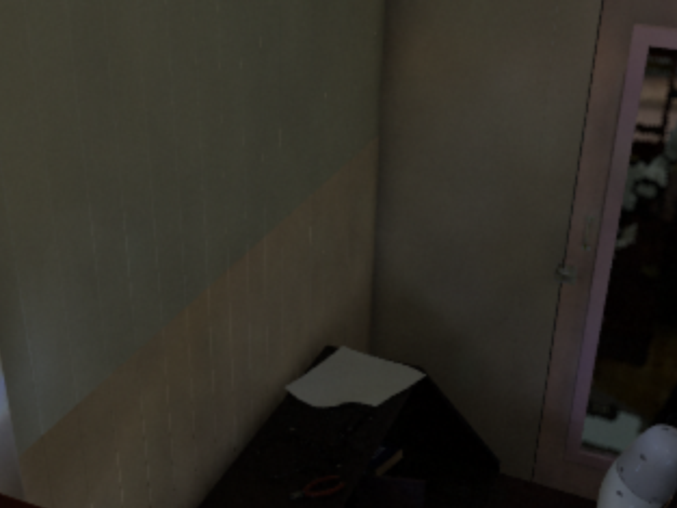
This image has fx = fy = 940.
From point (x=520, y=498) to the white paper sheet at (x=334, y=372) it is 1.9ft.
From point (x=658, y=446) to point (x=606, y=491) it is 0.4ft.
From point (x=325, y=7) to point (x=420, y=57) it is 1.5ft.
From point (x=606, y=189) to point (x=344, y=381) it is 2.8ft.
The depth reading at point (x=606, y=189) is 8.1ft.
